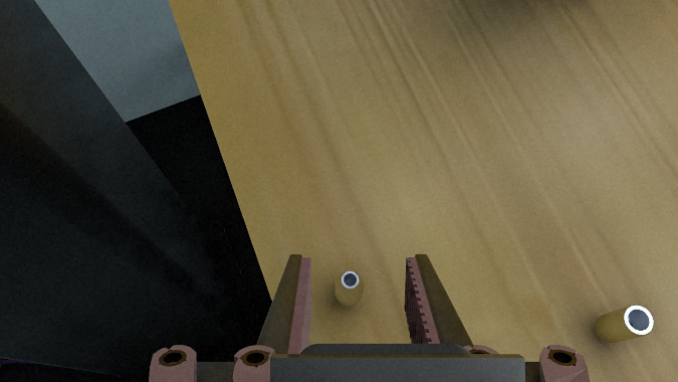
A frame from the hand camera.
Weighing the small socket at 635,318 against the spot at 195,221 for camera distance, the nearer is the small socket at 635,318.
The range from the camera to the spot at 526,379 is 13 cm.
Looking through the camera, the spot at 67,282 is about 31 cm away.
